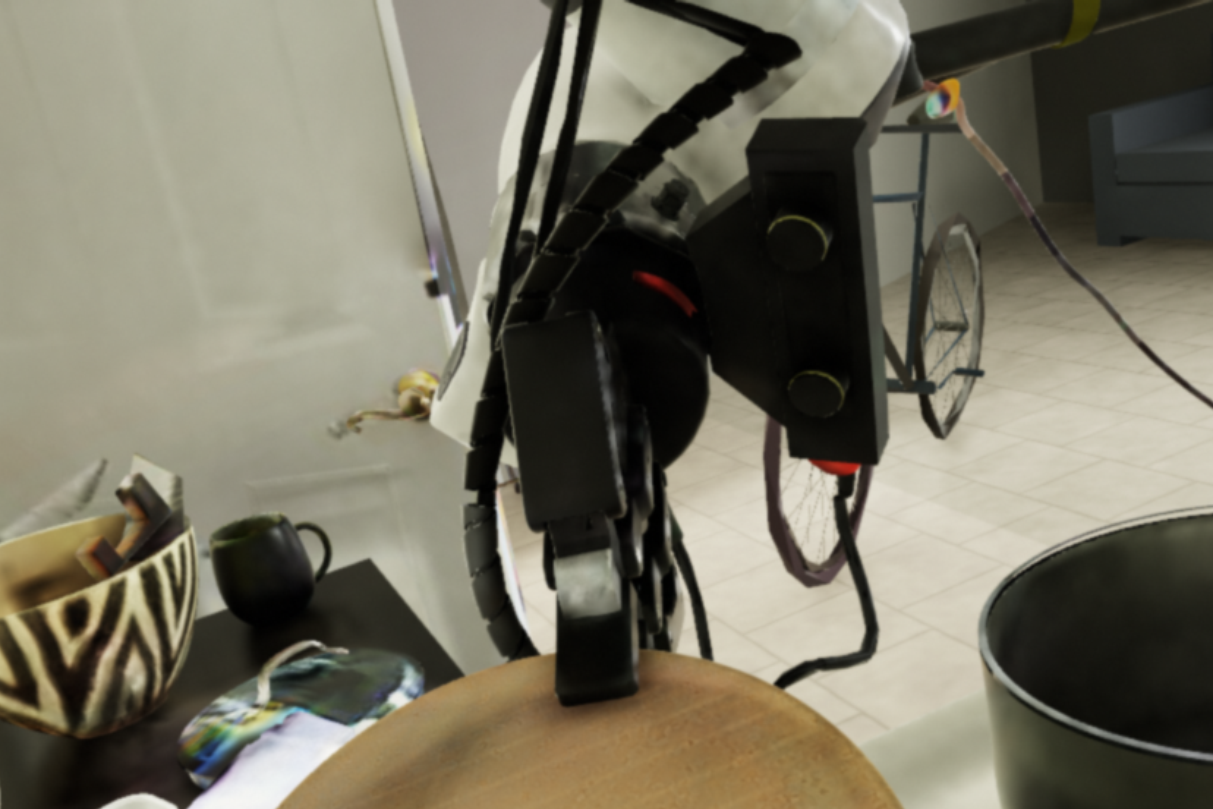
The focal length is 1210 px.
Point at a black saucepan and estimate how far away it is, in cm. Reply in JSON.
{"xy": [1188, 674], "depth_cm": 45.6}
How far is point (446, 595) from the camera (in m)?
1.638
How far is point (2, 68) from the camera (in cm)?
143.3
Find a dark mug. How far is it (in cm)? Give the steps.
Position in the image: (270, 575)
Endpoints: (216, 581), (332, 552)
Size in pixels = sqrt((332 - 216)^2 + (581 - 552)^2) = 120 px
Physical size: about 13.4 cm
Distance = focal length * physical size / size in pixels = 1210 * 13.4 / 120 = 135.1 cm
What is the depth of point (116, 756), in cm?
110.2
